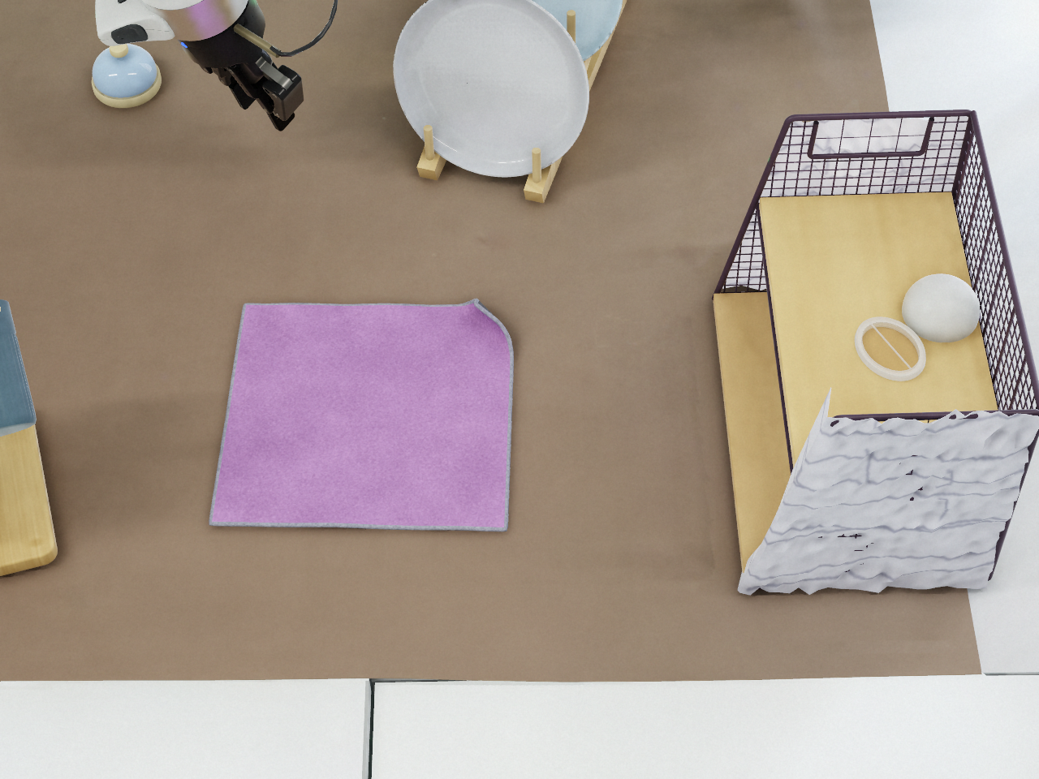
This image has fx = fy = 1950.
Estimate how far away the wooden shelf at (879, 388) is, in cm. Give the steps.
Real span ~ 38.1 cm
Edge pixels: (855, 112), (897, 587)
Span in pixels = sqrt((897 - 855)**2 + (587 - 112)**2) = 477 px
Depth = focal length * real span / span in pixels = 1950 * 38.1 / 477 = 155.8 cm
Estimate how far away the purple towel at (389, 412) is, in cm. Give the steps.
Real span ~ 24.4 cm
Edge pixels: (226, 410), (512, 415)
Span in pixels = sqrt((512 - 226)**2 + (415 - 410)**2) = 286 px
Depth = focal length * real span / span in pixels = 1950 * 24.4 / 286 = 166.4 cm
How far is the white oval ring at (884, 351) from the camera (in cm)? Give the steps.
Real span ~ 6.1 cm
Edge pixels: (857, 329), (923, 368)
Span in pixels = sqrt((923 - 857)**2 + (368 - 329)**2) = 77 px
Depth = focal length * real span / span in pixels = 1950 * 6.1 / 77 = 154.5 cm
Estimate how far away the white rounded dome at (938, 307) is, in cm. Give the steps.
Real span ~ 6.0 cm
Edge pixels: (902, 307), (979, 307)
Span in pixels = 979 - 902 = 77 px
Depth = focal length * real span / span in pixels = 1950 * 6.0 / 77 = 151.9 cm
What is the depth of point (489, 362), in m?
1.686
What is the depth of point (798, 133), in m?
1.566
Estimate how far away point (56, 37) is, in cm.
195.4
